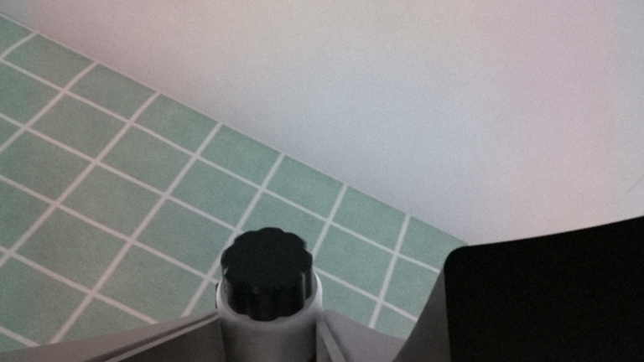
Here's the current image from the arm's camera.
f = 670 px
more remote of the spot at pixel (436,174) and the spot at pixel (560,14): The spot at pixel (436,174).
the spot at pixel (330,299) z distance from camera: 39 cm.
the spot at pixel (470,134) z distance from camera: 40 cm.
direct distance the spot at pixel (373,273)–the spot at pixel (560,14): 18 cm.
the spot at pixel (166,217) depth from viewpoint: 39 cm.
